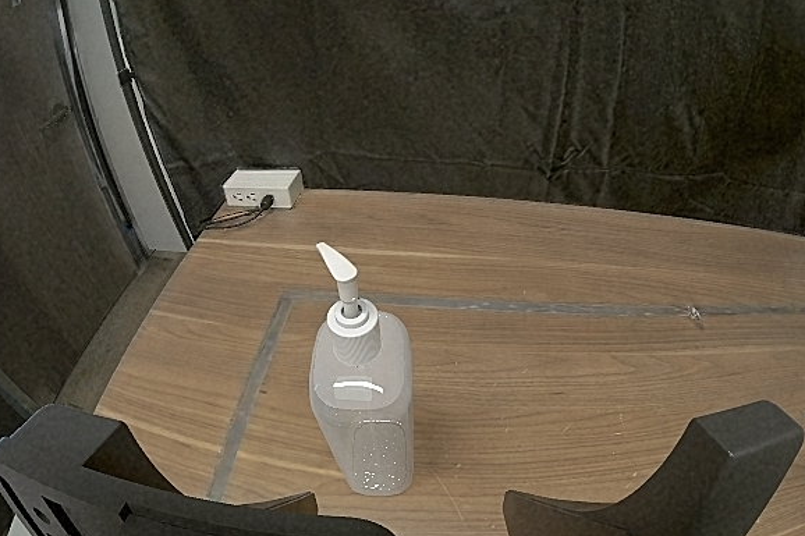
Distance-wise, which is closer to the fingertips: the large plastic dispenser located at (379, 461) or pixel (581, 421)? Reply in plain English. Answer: The large plastic dispenser located at (379, 461).
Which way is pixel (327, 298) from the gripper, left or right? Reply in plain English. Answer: Easy: left.
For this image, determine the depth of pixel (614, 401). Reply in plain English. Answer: Pixel (614, 401) sits about 0.431 m away.
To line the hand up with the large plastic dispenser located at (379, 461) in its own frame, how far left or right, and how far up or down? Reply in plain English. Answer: Go 0.024 m to the left and 0.094 m down.
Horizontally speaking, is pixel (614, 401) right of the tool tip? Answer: Yes.
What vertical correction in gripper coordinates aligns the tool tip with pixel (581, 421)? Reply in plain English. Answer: In gripper coordinates, the vertical correction needed to align with pixel (581, 421) is 0.163 m down.
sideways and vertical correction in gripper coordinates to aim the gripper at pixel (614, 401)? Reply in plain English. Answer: In the tool frame, pointing the fingers straight at pixel (614, 401) calls for a shift of 0.243 m to the right and 0.155 m down.
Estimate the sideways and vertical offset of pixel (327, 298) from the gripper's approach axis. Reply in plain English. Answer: Aligning the claw with pixel (327, 298) in gripper coordinates takes 0.112 m to the left and 0.076 m down.
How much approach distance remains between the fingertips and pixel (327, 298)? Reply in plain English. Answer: Approximately 0.410 m.
